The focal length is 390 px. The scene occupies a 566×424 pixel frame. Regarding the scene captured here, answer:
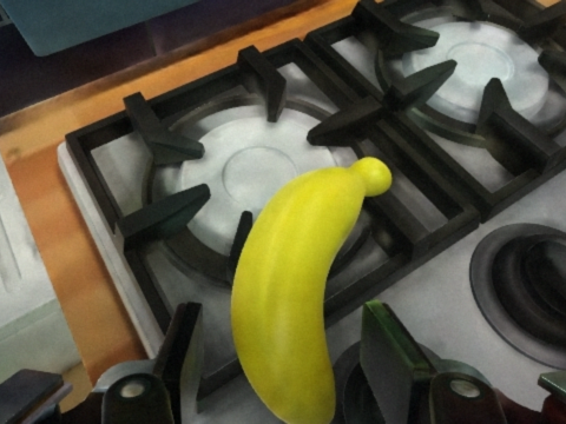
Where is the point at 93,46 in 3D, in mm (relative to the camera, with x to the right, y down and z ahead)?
(-106, -93, 214)

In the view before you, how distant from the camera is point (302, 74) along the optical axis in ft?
0.73

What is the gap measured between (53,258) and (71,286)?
1.7 cm

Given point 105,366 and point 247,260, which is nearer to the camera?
point 247,260

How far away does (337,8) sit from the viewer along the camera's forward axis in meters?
0.28

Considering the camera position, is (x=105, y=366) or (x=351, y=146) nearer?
(x=105, y=366)

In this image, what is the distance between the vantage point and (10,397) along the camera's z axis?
6.5cm

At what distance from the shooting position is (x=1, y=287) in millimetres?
166

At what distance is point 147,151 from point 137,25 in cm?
8.8

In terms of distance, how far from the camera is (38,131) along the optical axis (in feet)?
0.68

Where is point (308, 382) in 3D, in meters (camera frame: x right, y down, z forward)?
(0.006, 0.044, 0.102)

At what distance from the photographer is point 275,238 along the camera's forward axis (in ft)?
0.37

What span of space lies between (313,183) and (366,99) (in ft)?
0.27

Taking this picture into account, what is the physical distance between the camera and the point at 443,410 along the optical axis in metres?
0.07

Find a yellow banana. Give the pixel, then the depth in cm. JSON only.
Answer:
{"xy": [295, 363], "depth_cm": 10.1}

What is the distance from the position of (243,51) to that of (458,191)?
0.406 ft

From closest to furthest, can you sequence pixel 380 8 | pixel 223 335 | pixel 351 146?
pixel 223 335 → pixel 351 146 → pixel 380 8

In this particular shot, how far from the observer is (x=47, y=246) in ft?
0.58
